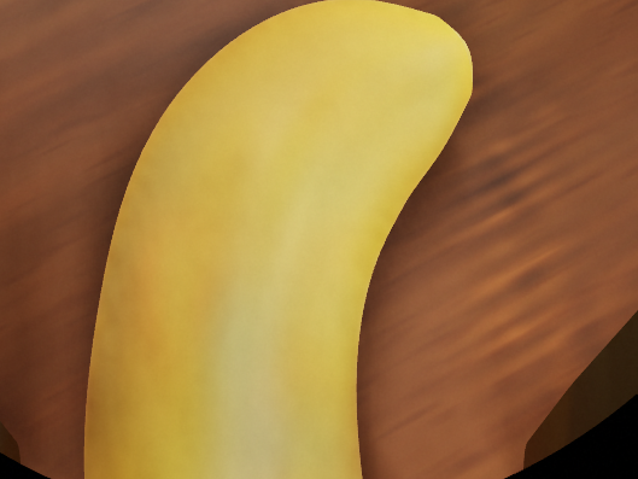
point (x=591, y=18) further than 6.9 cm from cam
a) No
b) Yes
b

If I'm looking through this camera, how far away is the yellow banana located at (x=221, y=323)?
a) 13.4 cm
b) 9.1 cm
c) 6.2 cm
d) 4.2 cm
b

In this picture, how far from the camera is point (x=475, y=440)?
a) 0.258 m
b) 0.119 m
b

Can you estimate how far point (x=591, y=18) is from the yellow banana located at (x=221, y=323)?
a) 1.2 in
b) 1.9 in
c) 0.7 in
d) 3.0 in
d

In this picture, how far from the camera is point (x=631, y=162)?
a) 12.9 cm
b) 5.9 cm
a

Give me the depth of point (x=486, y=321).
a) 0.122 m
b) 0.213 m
a

